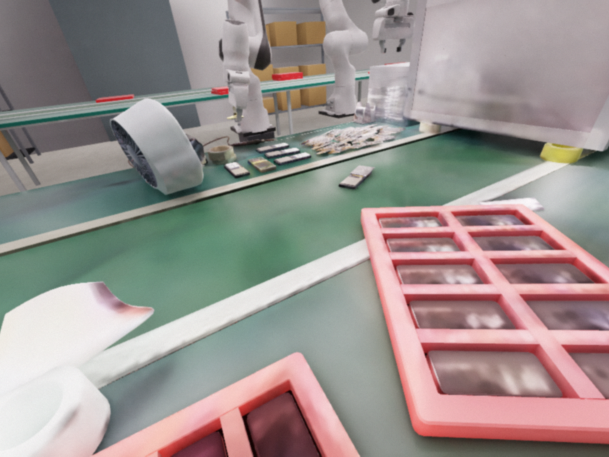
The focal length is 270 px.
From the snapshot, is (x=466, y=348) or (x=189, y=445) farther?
(x=466, y=348)

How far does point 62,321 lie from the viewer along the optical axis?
0.26 meters

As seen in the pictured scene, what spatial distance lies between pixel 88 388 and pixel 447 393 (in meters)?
0.35

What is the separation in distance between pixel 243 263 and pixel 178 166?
0.35 m

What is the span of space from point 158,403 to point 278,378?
5.40 inches

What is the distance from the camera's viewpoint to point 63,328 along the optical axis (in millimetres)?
261

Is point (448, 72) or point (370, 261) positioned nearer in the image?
point (370, 261)

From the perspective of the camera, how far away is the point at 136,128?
0.62 metres

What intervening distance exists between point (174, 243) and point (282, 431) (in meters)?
0.43

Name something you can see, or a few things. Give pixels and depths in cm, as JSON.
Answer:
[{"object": "curved white sheet", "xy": [79, 321], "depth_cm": 26.8}, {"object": "grey desk fan", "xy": [154, 141], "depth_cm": 63.9}]

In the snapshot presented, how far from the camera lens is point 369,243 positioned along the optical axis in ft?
1.57

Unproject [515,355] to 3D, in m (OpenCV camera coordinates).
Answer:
(0.229, 0.138, 0.297)

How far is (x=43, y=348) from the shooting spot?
256mm

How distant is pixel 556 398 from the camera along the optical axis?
0.26 metres

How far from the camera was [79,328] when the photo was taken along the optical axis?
0.885 feet

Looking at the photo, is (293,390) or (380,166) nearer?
(293,390)

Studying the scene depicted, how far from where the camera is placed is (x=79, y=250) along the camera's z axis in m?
0.56

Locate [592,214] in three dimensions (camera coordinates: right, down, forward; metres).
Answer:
(0.580, -0.028, 0.554)
